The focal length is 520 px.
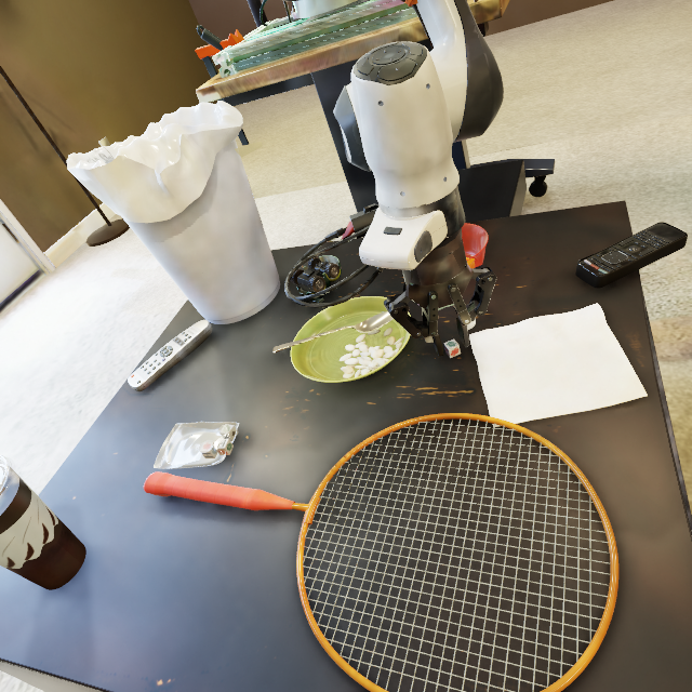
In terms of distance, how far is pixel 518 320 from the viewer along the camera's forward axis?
2.295 feet

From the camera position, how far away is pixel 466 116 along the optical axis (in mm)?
549

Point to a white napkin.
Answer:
(556, 359)

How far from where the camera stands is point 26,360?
6.342ft

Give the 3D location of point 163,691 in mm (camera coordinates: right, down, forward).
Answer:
(-168, 319, 476)

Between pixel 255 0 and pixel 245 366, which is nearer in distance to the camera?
pixel 245 366

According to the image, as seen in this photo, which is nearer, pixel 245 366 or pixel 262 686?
pixel 262 686

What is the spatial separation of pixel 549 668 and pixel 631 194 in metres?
1.521

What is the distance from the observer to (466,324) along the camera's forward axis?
0.655 metres

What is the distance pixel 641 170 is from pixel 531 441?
146.1 centimetres

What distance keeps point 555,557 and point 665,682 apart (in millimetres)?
112

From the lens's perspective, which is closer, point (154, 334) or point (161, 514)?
point (161, 514)

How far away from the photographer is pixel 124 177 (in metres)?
0.714

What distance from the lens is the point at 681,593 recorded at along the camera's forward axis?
410mm

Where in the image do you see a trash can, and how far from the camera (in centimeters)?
(223, 294), 87.3 centimeters

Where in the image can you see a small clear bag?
(212,441)

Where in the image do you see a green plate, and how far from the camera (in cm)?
[311, 363], 76.3 cm

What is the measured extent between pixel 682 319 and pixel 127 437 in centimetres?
114.3

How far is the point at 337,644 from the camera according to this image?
460mm

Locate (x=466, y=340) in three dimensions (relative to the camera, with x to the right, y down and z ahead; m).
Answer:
(0.156, -0.008, 0.669)

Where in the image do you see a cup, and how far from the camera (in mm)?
(27, 551), 555 mm

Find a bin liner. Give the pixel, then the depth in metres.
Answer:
(167,164), 0.700 metres

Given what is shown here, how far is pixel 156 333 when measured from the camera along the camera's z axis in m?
1.785
